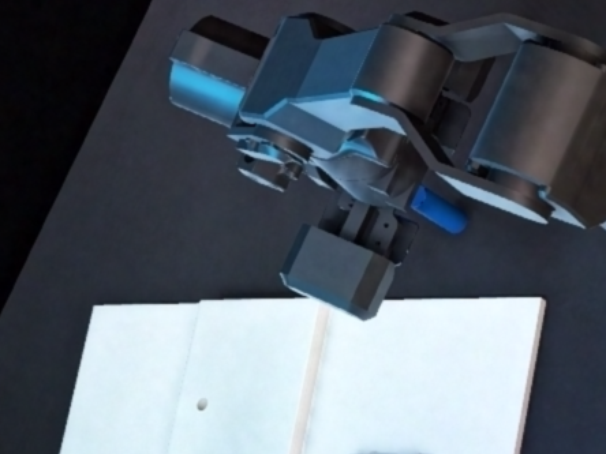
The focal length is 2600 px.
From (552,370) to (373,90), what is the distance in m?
0.434

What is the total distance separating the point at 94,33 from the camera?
7.853ft

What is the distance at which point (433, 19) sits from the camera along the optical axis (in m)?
1.588

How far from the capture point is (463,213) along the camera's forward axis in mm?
1703

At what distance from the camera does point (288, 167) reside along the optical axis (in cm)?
156.6

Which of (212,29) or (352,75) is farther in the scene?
(212,29)

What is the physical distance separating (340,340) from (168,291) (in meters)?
0.172

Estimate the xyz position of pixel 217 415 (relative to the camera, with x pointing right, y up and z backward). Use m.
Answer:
(-0.057, -0.126, -1.748)

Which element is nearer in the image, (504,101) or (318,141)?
(504,101)

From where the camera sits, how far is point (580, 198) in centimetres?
119.3

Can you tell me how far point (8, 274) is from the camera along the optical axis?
2382 millimetres

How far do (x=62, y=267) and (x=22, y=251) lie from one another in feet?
1.557

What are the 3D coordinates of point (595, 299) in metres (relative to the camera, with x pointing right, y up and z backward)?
(0.182, -0.045, -1.621)

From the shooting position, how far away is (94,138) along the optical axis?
1.948 m

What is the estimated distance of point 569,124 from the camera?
1.181 m

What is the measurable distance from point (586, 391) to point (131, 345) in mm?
380
